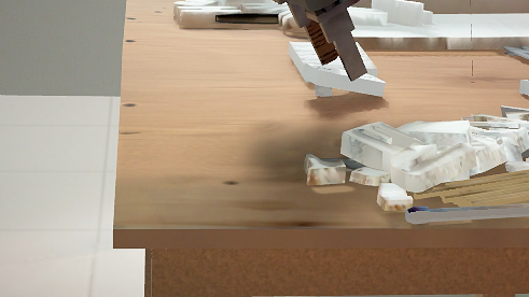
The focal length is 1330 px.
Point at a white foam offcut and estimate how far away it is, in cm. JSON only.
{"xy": [388, 199], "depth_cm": 82.7}
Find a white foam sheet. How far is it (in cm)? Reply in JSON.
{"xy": [492, 25], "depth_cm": 139.7}
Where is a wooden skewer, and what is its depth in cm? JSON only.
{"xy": [454, 198], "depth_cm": 83.3}
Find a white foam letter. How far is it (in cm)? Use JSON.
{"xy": [403, 13], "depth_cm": 137.7}
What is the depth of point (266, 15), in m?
1.404
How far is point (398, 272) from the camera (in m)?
0.845
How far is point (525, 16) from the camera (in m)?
1.459
